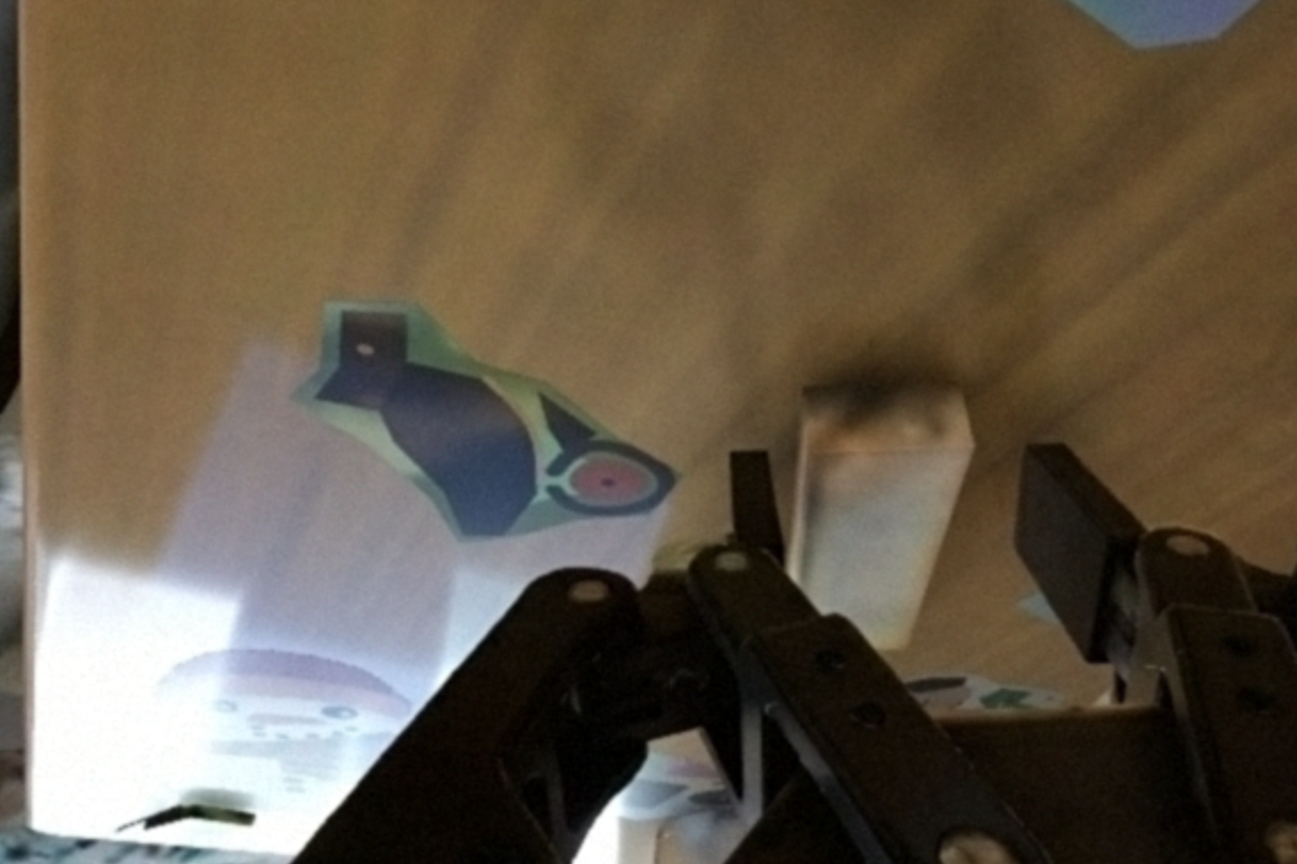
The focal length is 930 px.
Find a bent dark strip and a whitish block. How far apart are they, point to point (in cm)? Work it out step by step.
Bent dark strip: pixel (206, 821), depth ≈ 31.9 cm
Whitish block: pixel (862, 477), depth ≈ 15.1 cm
Gap across the image ≈ 23.5 cm
Depth gap = 31.9 - 15.1 = 16.8 cm
Distance = sqrt(gap across the image^2 + depth gap^2) = sqrt(23.5^2 + 16.8^2) = 28.9 cm
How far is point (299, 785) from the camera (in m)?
0.313
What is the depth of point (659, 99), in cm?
11.1
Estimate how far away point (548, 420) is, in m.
0.159
